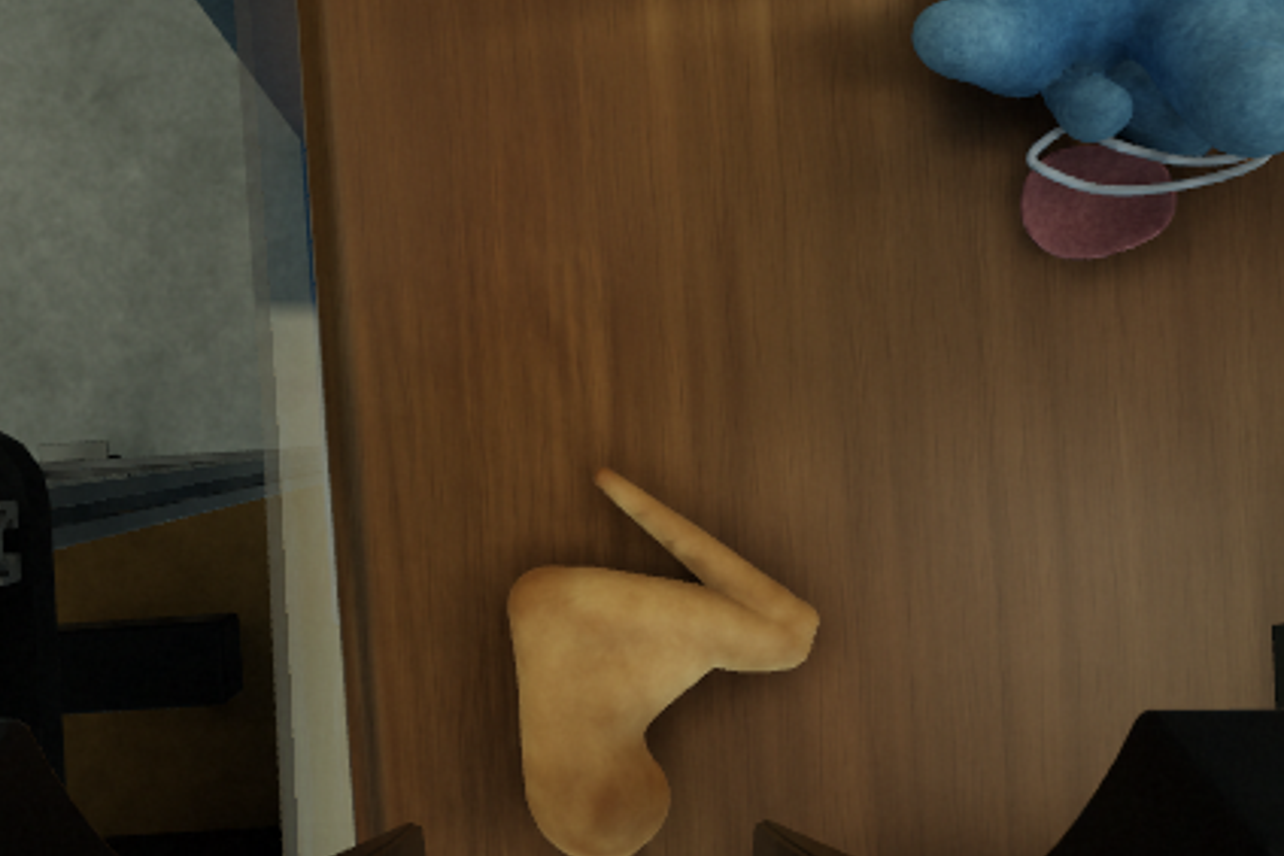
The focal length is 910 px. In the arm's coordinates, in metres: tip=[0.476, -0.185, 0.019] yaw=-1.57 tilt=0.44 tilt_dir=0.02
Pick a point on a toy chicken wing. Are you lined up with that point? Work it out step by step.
Toy chicken wing: at (596, 678)
Spot straight below the gripper: (589, 823)
Error right in the image ≈ 0.001 m
Error up in the image ≈ 0.024 m
Image right, in the arm's axes = (cos(yaw), sin(yaw)) = (cos(-1.57), sin(-1.57)) = (0.001, -1.000)
Image up, in the arm's axes = (-sin(yaw), cos(yaw)) = (1.000, 0.001)
Move = error right × image right + error up × image up = 0.001 × (0.001, -1.000) + 0.024 × (1.000, 0.001) = (0.024, -0.001) m
Target = tip + move = (0.476, -0.185) + (0.024, -0.001) = (0.500, -0.186) m
Distance to move = √(0.024² + (-0.001)²) = 0.024 m
Lined up (within 0.02 m)? 0.024 ≥ 0.02, so no
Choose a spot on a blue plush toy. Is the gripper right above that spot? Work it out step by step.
Blue plush toy: at (1148, 25)
Spot straight below the gripper: (589, 823)
Error right in the image ≈ 0.098 m
Error up in the image ≈ 0.138 m
Image right, in the arm's axes = (cos(yaw), sin(yaw)) = (cos(-1.57), sin(-1.57)) = (0.001, -1.000)
Image up, in the arm's axes = (-sin(yaw), cos(yaw)) = (1.000, 0.001)
Move = error right × image right + error up × image up = 0.098 × (0.001, -1.000) + 0.138 × (1.000, 0.001) = (0.138, -0.098) m
Target = tip + move = (0.476, -0.185) + (0.138, -0.098) = (0.614, -0.283) m
Distance to move = √(0.138² + (-0.098)²) = 0.169 m
Lined up (within 0.02 m)? 0.169 ≥ 0.02, so no
